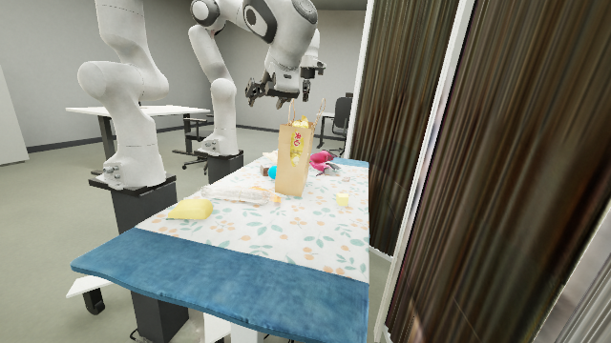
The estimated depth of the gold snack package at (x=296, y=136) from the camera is 79 cm.
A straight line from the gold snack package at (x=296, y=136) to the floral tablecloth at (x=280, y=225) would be 31 cm long.
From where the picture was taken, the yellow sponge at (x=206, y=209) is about 66 cm away.
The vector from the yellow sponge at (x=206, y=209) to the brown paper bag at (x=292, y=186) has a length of 30 cm.
